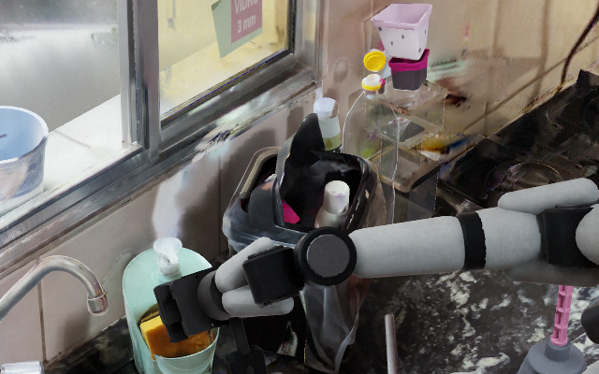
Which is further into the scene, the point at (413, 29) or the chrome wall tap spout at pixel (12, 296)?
The point at (413, 29) lies farther out.
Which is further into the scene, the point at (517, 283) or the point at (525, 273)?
The point at (517, 283) is farther.
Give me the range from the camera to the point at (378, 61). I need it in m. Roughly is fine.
I'd estimate 2.5 m.
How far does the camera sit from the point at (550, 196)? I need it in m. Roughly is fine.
The point at (550, 196) sits about 2.1 m away.
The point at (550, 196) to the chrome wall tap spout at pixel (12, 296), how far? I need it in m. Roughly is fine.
Approximately 0.6 m.
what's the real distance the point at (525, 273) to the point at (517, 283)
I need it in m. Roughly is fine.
About 0.5 m.
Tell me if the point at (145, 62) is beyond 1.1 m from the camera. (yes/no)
yes
